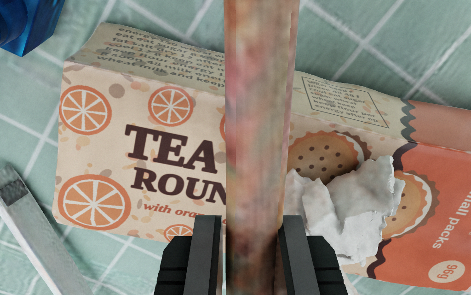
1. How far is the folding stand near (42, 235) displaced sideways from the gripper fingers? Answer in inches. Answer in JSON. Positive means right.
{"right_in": -4.8}
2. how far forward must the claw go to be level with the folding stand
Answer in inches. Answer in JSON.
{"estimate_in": 4.4}
